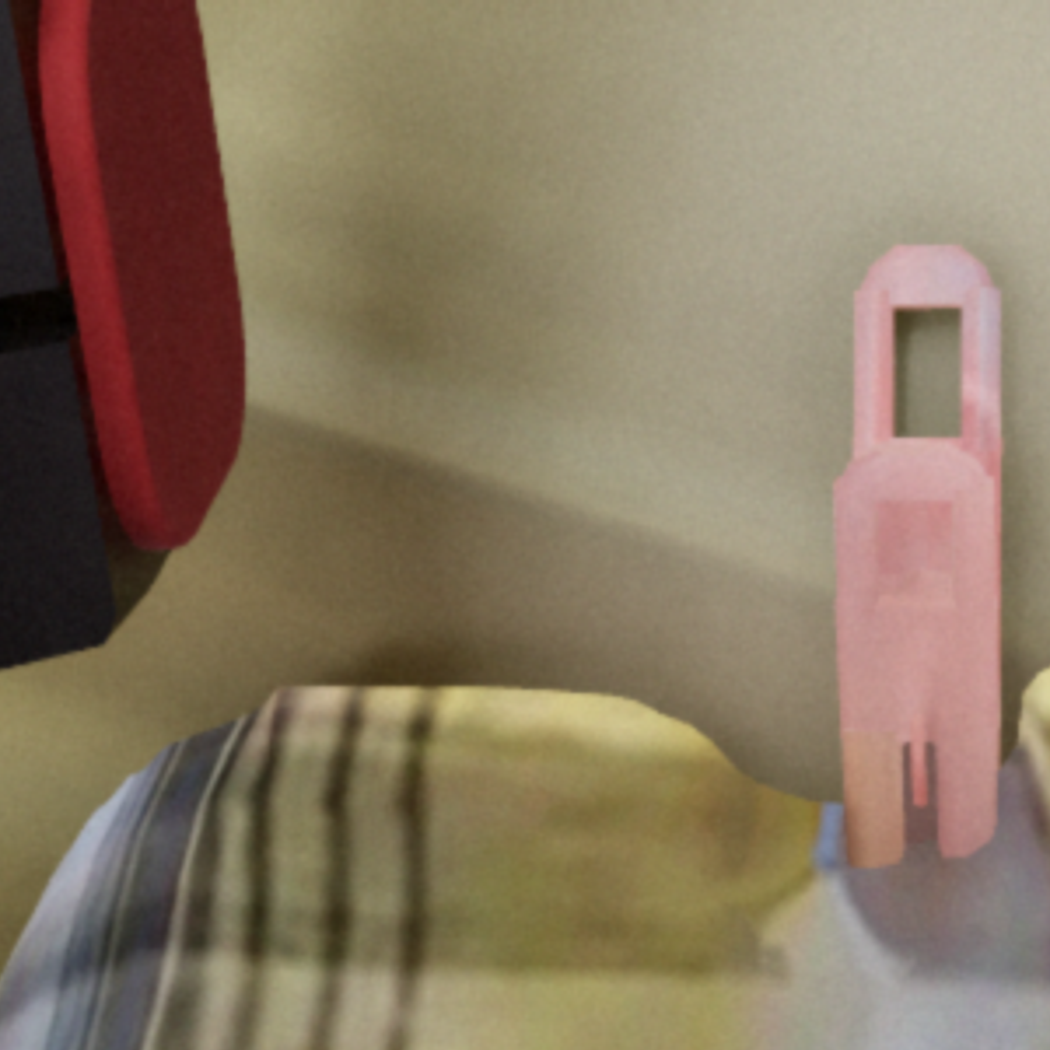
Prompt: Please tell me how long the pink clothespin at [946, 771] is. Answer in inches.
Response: 2.3

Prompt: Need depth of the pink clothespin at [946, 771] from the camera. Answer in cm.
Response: 23.7

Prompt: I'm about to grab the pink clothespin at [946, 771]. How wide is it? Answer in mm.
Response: 15

